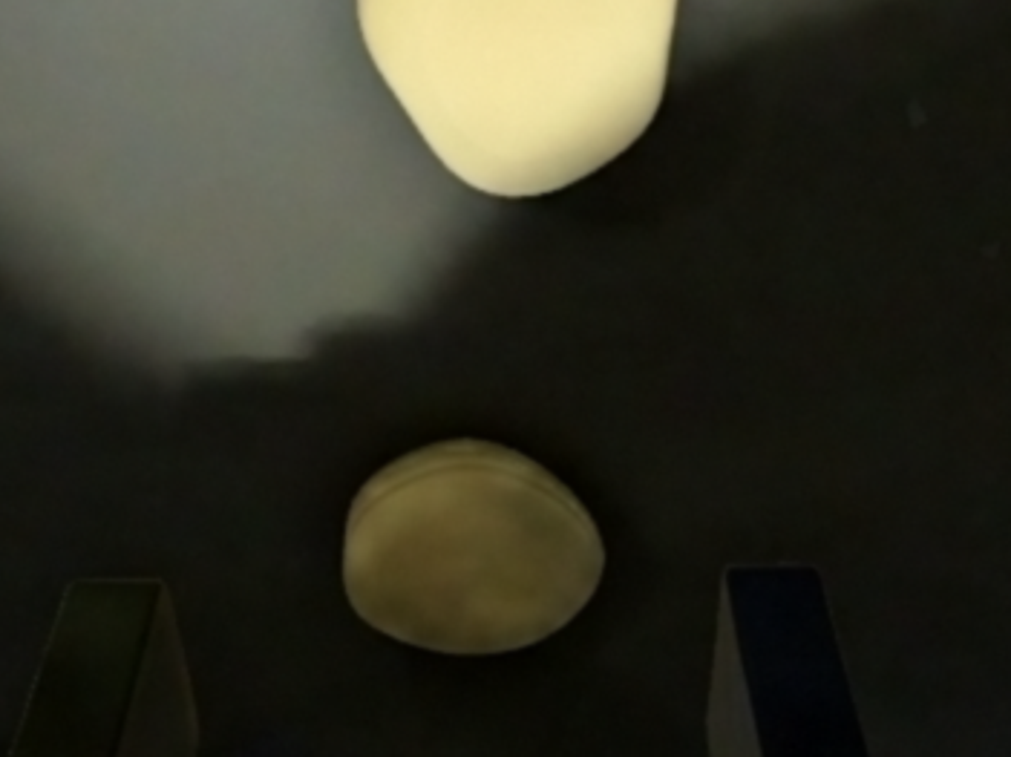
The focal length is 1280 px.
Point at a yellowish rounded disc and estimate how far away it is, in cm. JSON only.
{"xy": [459, 516], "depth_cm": 11.3}
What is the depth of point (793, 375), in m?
0.114
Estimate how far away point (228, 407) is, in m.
0.115
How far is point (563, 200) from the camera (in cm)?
10.3
